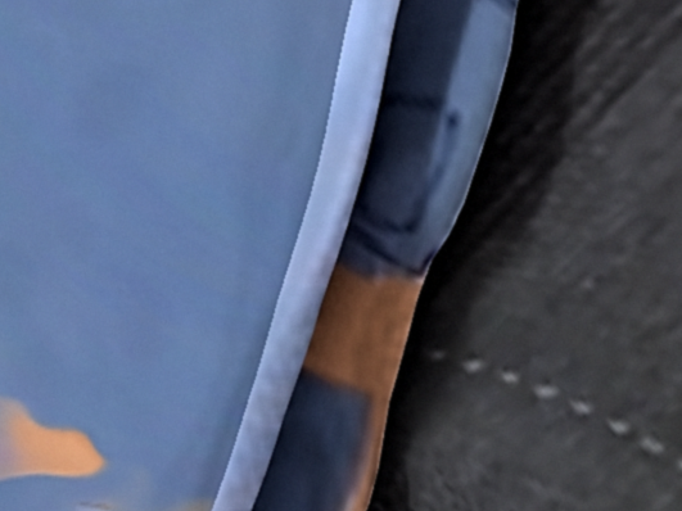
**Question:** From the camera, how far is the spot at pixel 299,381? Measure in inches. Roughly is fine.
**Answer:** 8

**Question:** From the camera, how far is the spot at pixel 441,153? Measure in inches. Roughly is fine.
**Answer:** 8

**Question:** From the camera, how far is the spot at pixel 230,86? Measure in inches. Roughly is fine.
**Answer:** 7

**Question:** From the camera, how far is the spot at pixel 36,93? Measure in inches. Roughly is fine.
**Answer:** 7

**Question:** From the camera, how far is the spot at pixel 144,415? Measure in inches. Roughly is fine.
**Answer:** 7

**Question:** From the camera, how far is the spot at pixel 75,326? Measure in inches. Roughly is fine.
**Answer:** 7

